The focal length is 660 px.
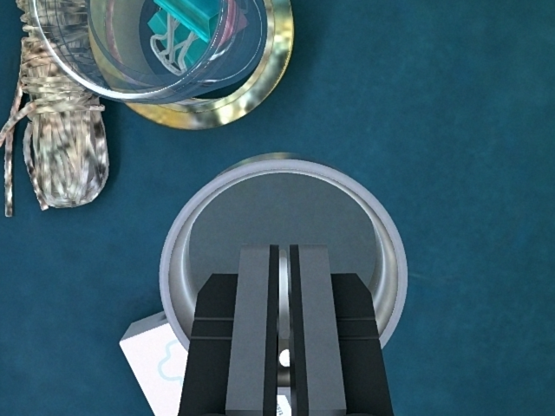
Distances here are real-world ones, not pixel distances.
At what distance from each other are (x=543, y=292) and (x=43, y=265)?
309 mm

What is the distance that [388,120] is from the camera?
0.384 meters

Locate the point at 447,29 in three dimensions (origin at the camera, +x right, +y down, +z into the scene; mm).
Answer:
(96, -101, 371)

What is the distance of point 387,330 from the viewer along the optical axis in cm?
13.6

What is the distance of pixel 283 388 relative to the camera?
13.9cm

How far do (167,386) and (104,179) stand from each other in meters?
0.129

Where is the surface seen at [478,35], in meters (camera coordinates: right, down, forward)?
(0.113, -0.097, 0.372)

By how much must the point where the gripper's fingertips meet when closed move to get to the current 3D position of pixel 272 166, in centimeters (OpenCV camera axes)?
(-0.2, -2.6, 1.0)

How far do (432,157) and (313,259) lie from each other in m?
0.291

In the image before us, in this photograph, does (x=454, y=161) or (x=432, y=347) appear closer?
(x=454, y=161)

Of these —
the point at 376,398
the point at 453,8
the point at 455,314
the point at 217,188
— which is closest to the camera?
the point at 376,398

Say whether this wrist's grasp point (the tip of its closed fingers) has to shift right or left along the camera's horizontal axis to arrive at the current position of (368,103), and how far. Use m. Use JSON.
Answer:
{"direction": "right", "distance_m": 0.052}

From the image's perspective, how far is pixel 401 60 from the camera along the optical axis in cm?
37.6

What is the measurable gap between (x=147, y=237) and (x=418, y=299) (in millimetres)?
171

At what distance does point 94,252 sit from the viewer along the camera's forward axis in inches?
16.03

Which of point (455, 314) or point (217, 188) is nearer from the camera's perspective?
point (217, 188)

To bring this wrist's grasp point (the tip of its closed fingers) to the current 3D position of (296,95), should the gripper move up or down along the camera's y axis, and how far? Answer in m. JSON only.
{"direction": "up", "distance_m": 0.083}

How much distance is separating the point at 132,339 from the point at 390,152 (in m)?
0.187

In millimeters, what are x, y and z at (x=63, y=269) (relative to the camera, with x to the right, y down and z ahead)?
(-133, 39, 410)

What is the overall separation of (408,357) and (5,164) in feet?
0.899

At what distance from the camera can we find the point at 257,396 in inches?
3.53

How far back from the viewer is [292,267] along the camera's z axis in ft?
0.363

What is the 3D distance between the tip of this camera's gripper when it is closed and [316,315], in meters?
0.017

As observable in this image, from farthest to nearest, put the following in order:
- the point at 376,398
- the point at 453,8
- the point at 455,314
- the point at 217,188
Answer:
the point at 455,314 > the point at 453,8 > the point at 217,188 > the point at 376,398

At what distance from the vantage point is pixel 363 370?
0.098 metres

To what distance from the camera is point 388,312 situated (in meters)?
0.137

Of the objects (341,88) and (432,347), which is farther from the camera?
(432,347)
